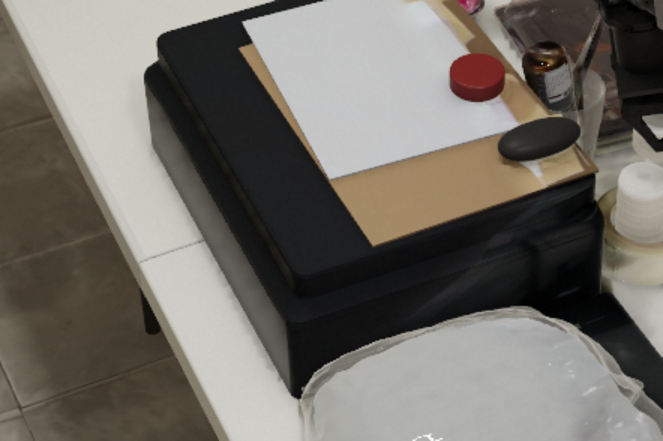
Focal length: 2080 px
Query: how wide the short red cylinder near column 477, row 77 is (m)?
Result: Close to 0.06 m.
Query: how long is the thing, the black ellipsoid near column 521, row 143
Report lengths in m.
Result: close to 0.09 m
